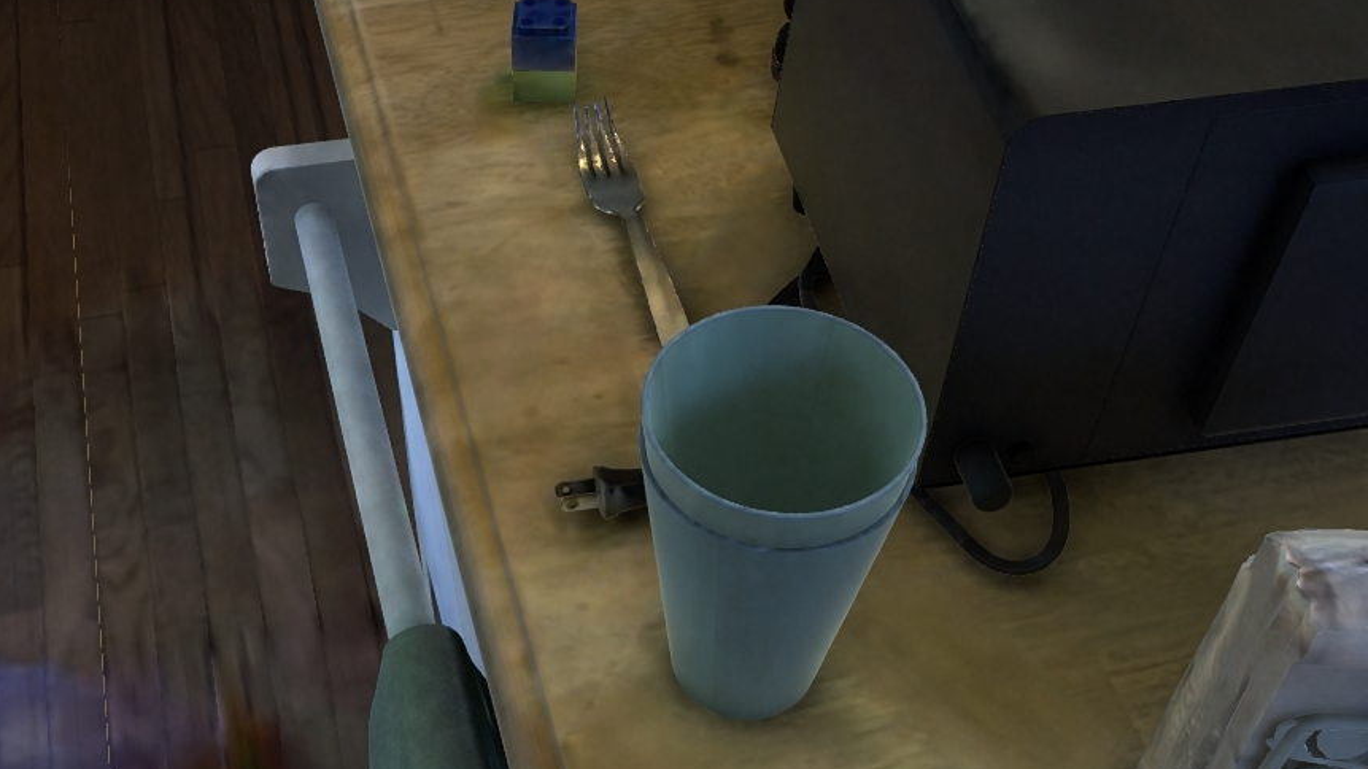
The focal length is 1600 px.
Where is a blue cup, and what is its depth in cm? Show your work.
Location: (745, 382)
Edges: (643, 426), (925, 426)
Size in the image = 925 - 643 = 282 px
Actual size ≈ 8.8 cm
Distance = focal length × actual size / size in the image = 1600 × 8.8 / 282 = 49.9 cm
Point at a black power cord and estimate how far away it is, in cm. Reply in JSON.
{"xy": [1058, 491], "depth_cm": 61.5}
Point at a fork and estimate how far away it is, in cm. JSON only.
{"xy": [656, 291], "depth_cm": 72.4}
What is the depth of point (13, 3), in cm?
243.4
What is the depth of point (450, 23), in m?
0.87
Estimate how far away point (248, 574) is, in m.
1.75
